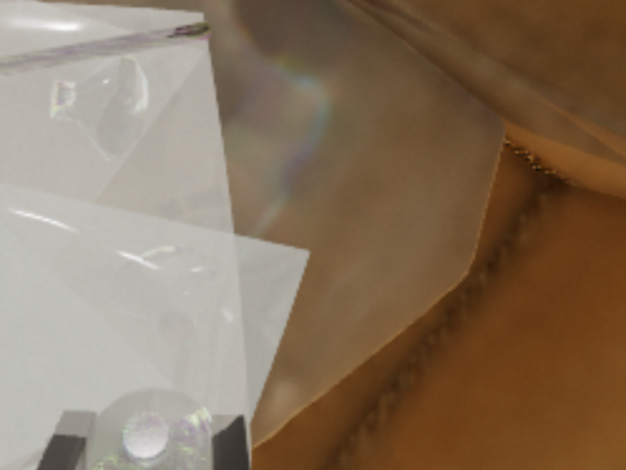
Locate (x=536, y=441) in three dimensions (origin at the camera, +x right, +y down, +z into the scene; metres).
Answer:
(0.059, 0.055, 0.220)

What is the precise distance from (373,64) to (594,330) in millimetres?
98

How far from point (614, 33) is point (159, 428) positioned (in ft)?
0.318

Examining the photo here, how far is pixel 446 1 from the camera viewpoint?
0.426 ft

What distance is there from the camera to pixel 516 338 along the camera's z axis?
10.05 inches

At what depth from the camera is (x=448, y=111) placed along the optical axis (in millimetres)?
203

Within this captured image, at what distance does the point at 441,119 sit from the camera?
202 mm

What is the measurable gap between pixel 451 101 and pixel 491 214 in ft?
0.339

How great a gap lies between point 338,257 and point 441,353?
0.098m

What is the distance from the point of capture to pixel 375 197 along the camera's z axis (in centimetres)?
20.2

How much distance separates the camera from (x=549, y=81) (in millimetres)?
140

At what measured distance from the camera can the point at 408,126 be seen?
199 mm

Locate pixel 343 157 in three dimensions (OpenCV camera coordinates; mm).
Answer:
(7, -19, 193)

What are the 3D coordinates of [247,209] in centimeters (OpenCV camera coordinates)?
(-1.6, -0.6, 19.2)

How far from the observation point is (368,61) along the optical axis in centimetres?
19.0

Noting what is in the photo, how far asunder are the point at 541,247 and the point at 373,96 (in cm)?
10.9

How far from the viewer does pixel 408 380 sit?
0.295m
